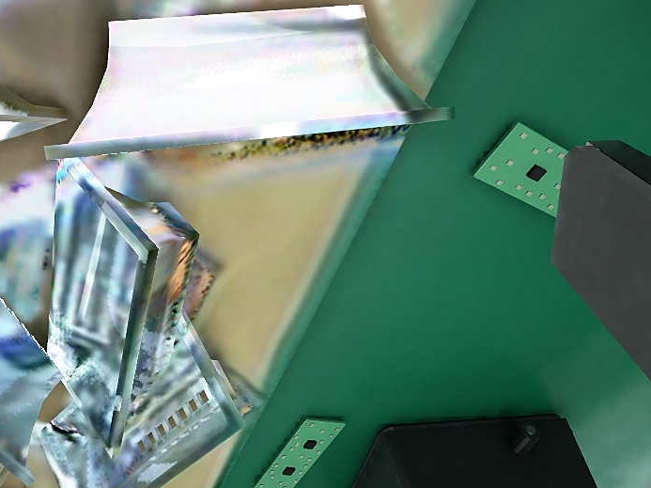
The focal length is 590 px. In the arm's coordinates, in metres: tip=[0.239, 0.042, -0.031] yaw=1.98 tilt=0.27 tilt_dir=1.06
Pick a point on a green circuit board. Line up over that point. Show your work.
Green circuit board: at (520, 168)
Spot straight below the gripper: (247, 138)
Offset right in the image ≈ 0.074 m
Offset up in the image ≈ -0.040 m
Image right, in the arm's axes = (cos(yaw), sin(yaw)) = (cos(1.98), sin(1.98)) = (-0.398, 0.917)
Image up, in the arm's axes = (-sin(yaw), cos(yaw)) = (-0.917, -0.398)
Move = offset right · image right + offset up · image up = 0.074 · (-0.398, 0.917) + (-0.040) · (-0.917, -0.398) = (0.007, 0.084) m
Goal = tip + move = (0.239, 0.042) + (0.007, 0.084) = (0.246, 0.126) m
Distance to move = √(0.007² + 0.084²) = 0.084 m
Already lined up (within 0.02 m)? 0.084 ≥ 0.02, so no
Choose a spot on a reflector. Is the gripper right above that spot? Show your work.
Reflector: at (97, 325)
Spot straight below the gripper: (247, 138)
Offset right in the image ≈ -0.037 m
Offset up in the image ≈ -0.063 m
Image right, in the arm's axes = (cos(yaw), sin(yaw)) = (cos(1.98), sin(1.98)) = (-0.398, 0.917)
Image up, in the arm's axes = (-sin(yaw), cos(yaw)) = (-0.917, -0.398)
Move = offset right · image right + offset up · image up = -0.037 · (-0.398, 0.917) + (-0.063) · (-0.917, -0.398) = (0.072, -0.009) m
Goal = tip + move = (0.239, 0.042) + (0.072, -0.009) = (0.311, 0.033) m
Distance to move = √(0.072² + (-0.009)²) = 0.073 m
Lined up (within 0.02 m)? 0.073 ≥ 0.02, so no
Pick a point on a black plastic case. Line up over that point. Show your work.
Black plastic case: at (492, 451)
Spot straight below the gripper: (247, 138)
Offset right in the image ≈ 0.087 m
Offset up in the image ≈ -0.160 m
Image right, in the arm's axes = (cos(yaw), sin(yaw)) = (cos(1.98), sin(1.98)) = (-0.398, 0.917)
Image up, in the arm's axes = (-sin(yaw), cos(yaw)) = (-0.917, -0.398)
Move = offset right · image right + offset up · image up = 0.087 · (-0.398, 0.917) + (-0.160) · (-0.917, -0.398) = (0.112, 0.143) m
Goal = tip + move = (0.239, 0.042) + (0.112, 0.143) = (0.351, 0.185) m
Distance to move = √(0.112² + 0.143²) = 0.182 m
Already lined up (within 0.02 m)? 0.182 ≥ 0.02, so no
